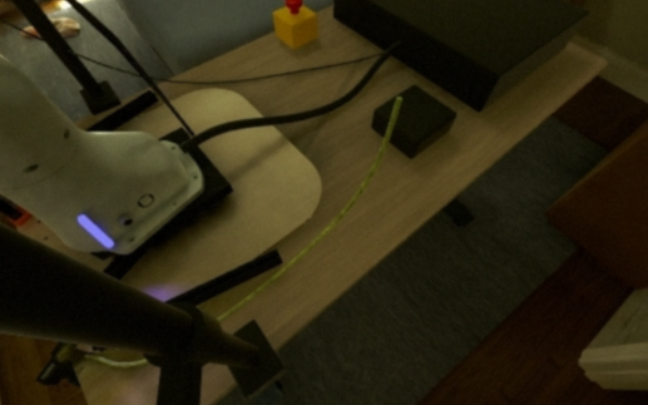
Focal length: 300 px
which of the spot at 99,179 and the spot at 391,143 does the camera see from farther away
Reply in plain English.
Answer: Depth comparison of the spot at 99,179 and the spot at 391,143: the farther is the spot at 391,143.
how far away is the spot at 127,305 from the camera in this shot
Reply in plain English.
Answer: The spot at 127,305 appears at a camera distance of 131 mm.
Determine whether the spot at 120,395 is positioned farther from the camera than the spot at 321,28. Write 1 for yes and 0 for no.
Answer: 0
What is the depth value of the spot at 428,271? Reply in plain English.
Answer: From the viewpoint of this photo, the spot at 428,271 is 1278 mm away.
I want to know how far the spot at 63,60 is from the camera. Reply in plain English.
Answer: From where the picture was taken, the spot at 63,60 is about 583 mm away.
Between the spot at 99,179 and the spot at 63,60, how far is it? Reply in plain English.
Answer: As the crow flies, the spot at 63,60 to the spot at 99,179 is 374 mm.
